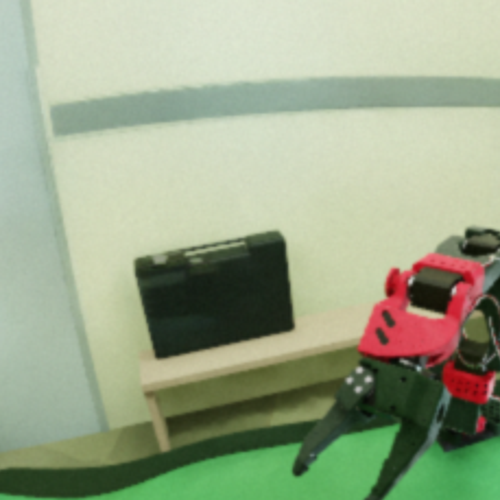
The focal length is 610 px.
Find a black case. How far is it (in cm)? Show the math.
Position in the image: (260, 298)
Edges: (144, 309), (290, 280)
Size in pixels = √((290 - 144)² + (309 - 280)²) = 149 px
Real size ≈ 41.3 cm
Distance = focal length · real size / size in pixels = 610 · 41.3 / 149 = 169.1 cm
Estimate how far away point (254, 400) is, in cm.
202.1
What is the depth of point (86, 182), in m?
1.545
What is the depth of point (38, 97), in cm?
139.4
